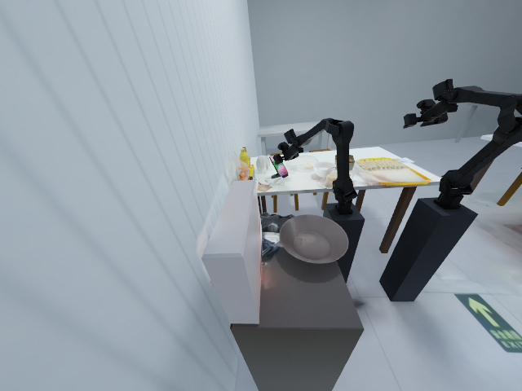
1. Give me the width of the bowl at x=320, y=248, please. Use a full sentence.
In reality, the bowl at x=320, y=248 is 236 mm wide.
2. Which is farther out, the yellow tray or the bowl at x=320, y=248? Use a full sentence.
In terms of distance to the camera, between the yellow tray and the bowl at x=320, y=248 the larger belongs to the yellow tray.
